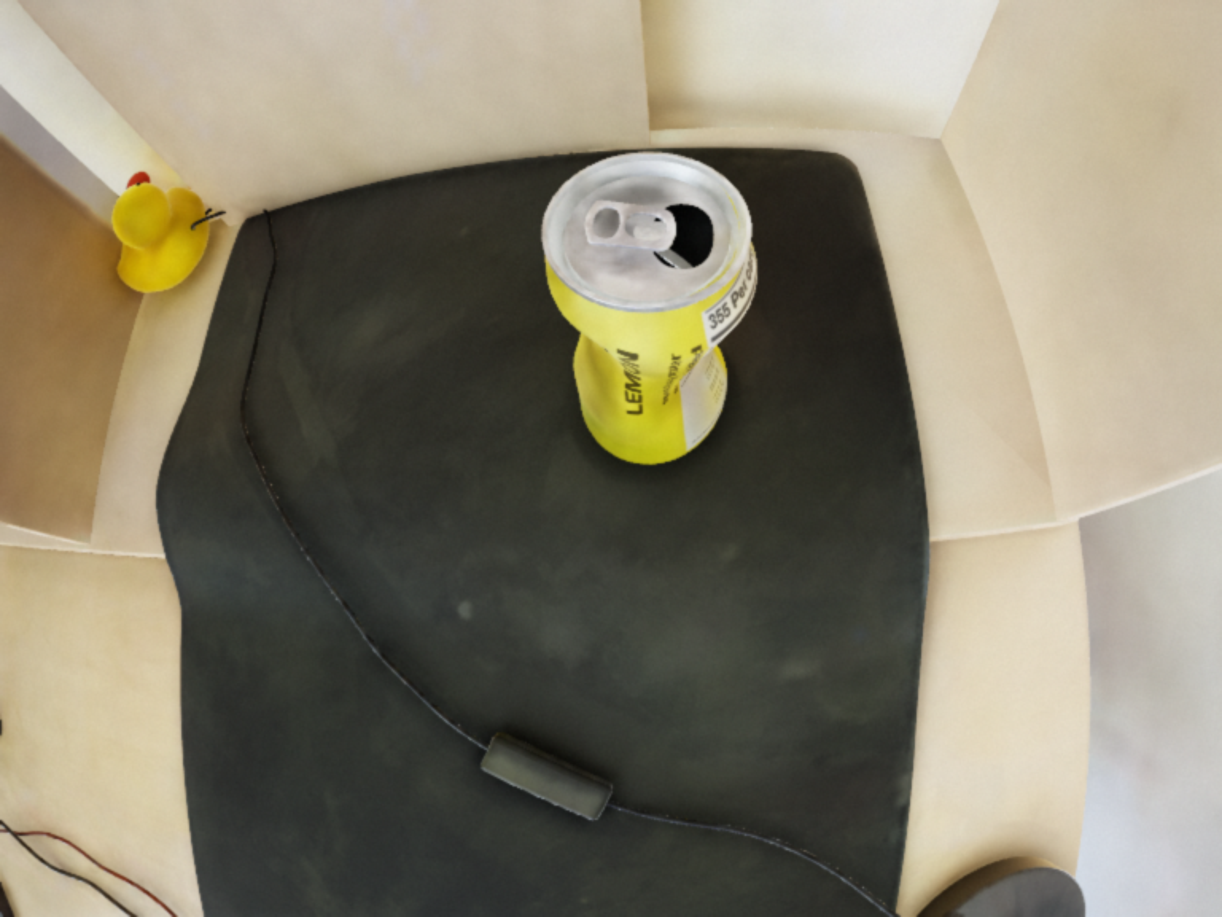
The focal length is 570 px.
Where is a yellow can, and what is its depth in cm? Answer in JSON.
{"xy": [669, 304], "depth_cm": 12.9}
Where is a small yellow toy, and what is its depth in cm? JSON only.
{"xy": [166, 236], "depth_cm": 28.7}
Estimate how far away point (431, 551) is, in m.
0.246
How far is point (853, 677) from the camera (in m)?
0.228
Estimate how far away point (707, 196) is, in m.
0.144
